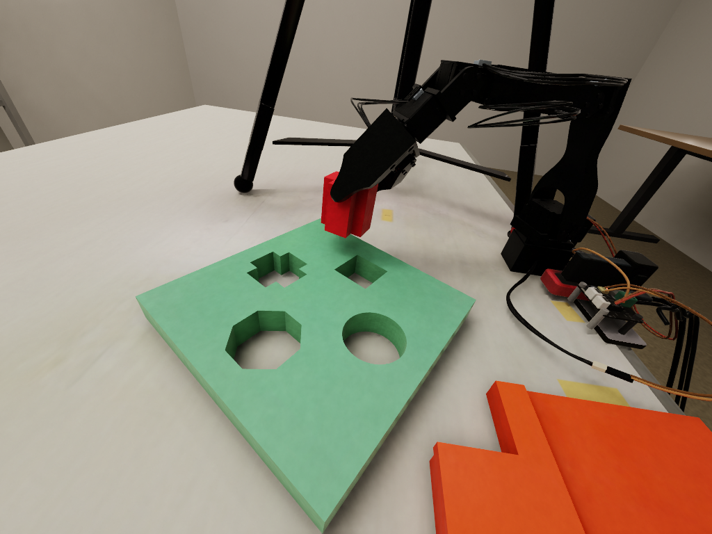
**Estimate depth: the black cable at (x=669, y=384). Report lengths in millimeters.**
282 millimetres

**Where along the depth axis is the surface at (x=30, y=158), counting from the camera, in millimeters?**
385 millimetres

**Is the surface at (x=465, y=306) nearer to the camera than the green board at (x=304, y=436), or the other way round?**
The green board at (x=304, y=436)

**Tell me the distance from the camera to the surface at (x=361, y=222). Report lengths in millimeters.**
227 millimetres

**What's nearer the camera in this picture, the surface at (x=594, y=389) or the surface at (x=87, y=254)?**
The surface at (x=594, y=389)

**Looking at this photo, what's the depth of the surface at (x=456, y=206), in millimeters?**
422 millimetres

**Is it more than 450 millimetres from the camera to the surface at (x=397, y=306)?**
No

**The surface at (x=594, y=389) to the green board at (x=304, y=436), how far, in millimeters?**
201 millimetres

